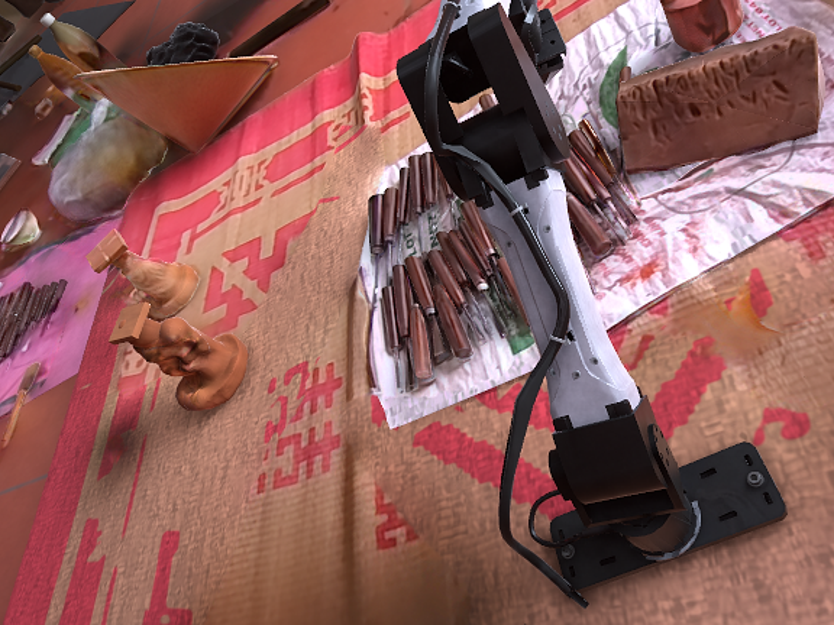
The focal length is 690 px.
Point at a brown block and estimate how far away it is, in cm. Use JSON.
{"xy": [781, 86], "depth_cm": 71.2}
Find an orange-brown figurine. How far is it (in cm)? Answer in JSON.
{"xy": [203, 389], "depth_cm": 103.4}
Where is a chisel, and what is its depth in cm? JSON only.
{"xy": [423, 353], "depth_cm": 84.6}
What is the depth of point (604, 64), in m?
0.94
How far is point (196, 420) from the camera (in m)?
1.07
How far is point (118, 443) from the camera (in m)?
1.15
